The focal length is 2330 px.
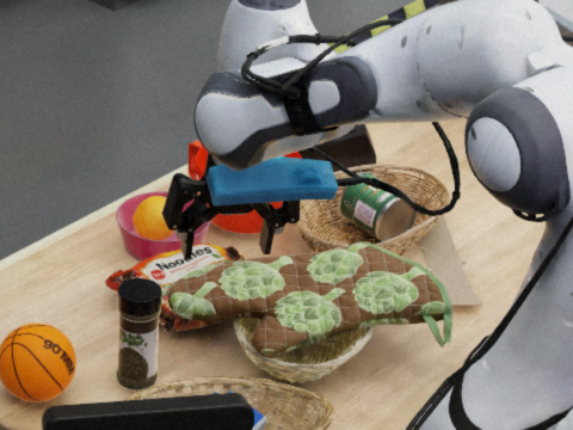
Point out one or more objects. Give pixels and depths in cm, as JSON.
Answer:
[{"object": "orange mini basketball", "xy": [41, 367], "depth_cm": 259.0}]

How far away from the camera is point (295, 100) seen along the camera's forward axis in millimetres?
2246

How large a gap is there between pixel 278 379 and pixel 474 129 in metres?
0.736

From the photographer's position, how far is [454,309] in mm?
2855

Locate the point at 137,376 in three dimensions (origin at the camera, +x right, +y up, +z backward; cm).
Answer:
(-17.0, -18.5, -266.1)

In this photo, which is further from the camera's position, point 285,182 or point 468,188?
point 468,188

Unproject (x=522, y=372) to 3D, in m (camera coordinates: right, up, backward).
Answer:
(0.219, -0.146, -2.161)

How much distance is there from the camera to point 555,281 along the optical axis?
6.873 feet

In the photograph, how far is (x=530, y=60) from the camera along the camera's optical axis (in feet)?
6.872

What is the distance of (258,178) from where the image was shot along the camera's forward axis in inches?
96.51

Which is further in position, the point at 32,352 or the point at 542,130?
the point at 32,352

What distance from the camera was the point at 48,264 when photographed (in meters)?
2.886

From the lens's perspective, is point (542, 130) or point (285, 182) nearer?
point (542, 130)

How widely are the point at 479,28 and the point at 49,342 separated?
0.731 meters

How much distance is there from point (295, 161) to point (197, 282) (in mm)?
308

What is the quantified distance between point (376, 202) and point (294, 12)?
0.579m

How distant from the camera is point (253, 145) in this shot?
2.310 metres

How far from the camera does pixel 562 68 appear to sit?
207.8 cm
